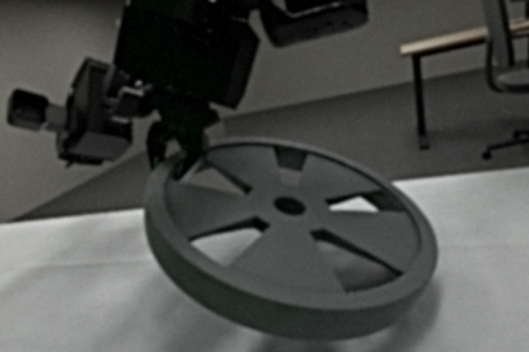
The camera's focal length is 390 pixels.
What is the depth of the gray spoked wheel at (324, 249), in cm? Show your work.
Physical size: about 25.4 cm
Edge pixels: (144, 204), (432, 276)
Apparent size = sqrt((432 - 144)^2 + (276 - 204)^2) = 297 px
Distance = focal length * physical size / apparent size = 390 * 25.4 / 297 = 33.4 cm
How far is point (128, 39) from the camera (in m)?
0.383
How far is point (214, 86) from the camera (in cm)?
37.0
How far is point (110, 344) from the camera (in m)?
0.412
